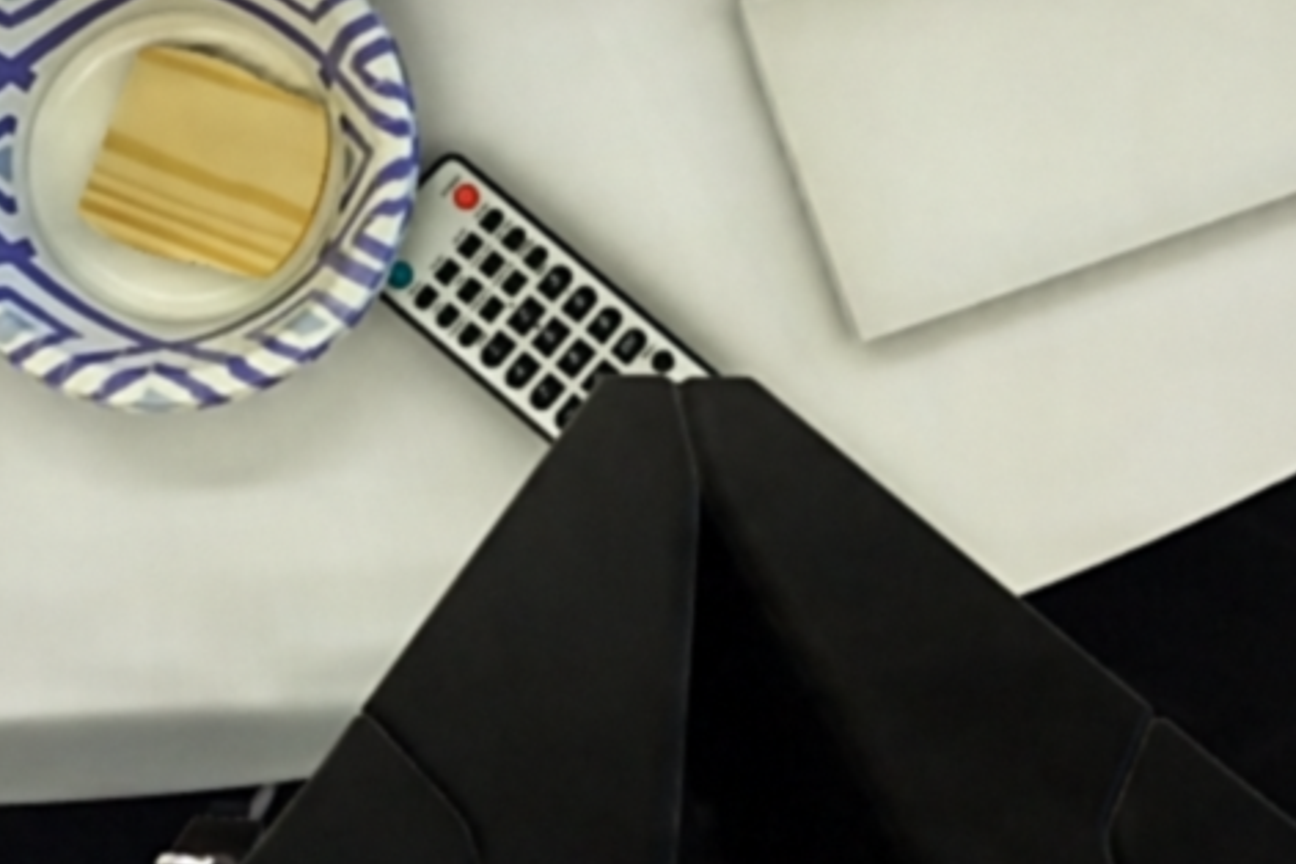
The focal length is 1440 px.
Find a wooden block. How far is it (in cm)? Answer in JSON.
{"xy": [188, 138], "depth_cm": 44.7}
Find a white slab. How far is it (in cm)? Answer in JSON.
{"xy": [1250, 17], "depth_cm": 44.5}
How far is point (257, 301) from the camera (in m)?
0.451
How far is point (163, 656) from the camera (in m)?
0.456
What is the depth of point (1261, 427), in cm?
45.4
